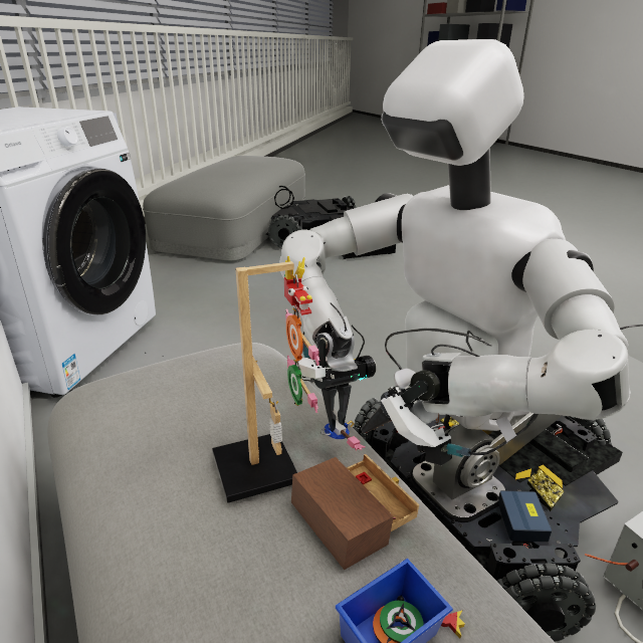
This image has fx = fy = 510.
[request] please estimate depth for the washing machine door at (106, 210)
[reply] Approximately 1.671 m
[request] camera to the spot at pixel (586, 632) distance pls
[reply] Approximately 1.029 m
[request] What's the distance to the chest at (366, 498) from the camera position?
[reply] Approximately 0.771 m
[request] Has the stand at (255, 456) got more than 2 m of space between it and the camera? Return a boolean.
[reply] False
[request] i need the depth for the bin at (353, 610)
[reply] Approximately 0.639 m
